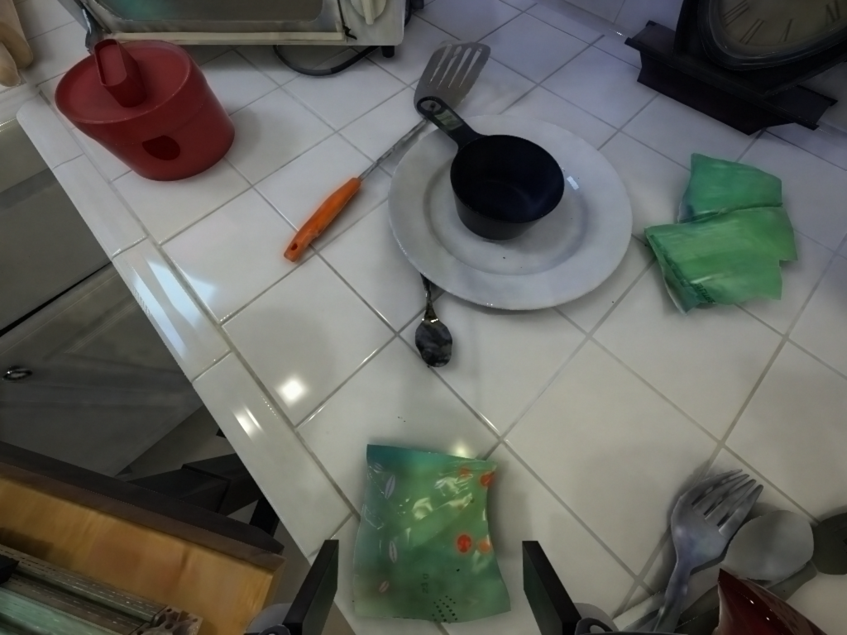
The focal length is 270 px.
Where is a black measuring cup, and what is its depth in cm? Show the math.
Location: (500, 197)
Edge pixels: (458, 215), (496, 134)
Size in the image = sqrt((496 - 458)**2 + (215 - 134)**2) = 89 px
Real size ~ 7.6 cm
Depth = focal length * real size / size in the image = 270 * 7.6 / 89 = 23.1 cm
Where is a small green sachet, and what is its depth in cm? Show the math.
Location: (441, 565)
Edge pixels: (359, 529), (491, 541)
Size in the image = sqrt((491 - 359)**2 + (541 - 529)**2) = 133 px
Real size ~ 7.9 cm
Depth = focal length * real size / size in the image = 270 * 7.9 / 133 = 16.0 cm
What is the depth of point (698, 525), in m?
0.173
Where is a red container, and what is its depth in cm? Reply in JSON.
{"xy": [120, 83], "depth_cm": 22.1}
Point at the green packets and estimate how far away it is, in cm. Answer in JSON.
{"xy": [745, 245], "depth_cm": 22.5}
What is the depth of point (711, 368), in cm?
20.9
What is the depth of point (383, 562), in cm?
15.2
